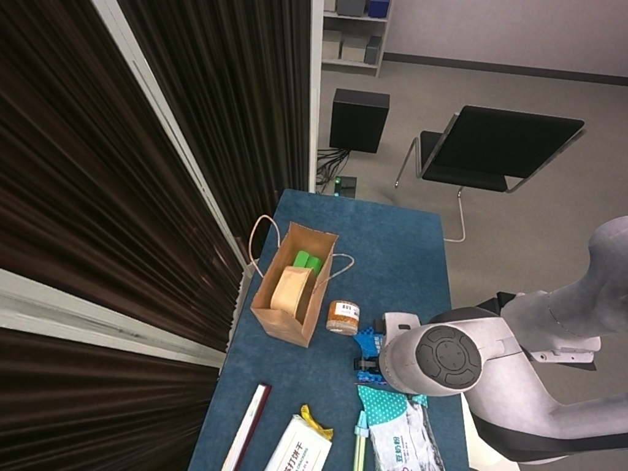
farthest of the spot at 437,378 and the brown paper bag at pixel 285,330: the brown paper bag at pixel 285,330
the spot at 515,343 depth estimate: 32.5 cm
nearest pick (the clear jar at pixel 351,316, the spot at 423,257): the clear jar at pixel 351,316
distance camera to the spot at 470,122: 100.1 cm
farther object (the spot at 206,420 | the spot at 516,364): the spot at 206,420
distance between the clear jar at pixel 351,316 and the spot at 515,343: 34.1 cm
